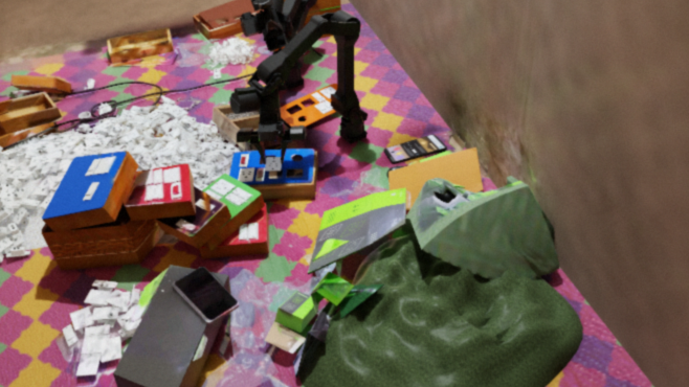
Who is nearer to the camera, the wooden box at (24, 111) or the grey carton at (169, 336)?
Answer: The nearer one is the grey carton.
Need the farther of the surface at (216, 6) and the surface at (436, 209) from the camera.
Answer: It's the surface at (216, 6).
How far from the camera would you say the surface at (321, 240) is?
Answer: 1.66 m, roughly.
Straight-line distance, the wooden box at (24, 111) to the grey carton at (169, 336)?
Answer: It comes to 1.21 m.
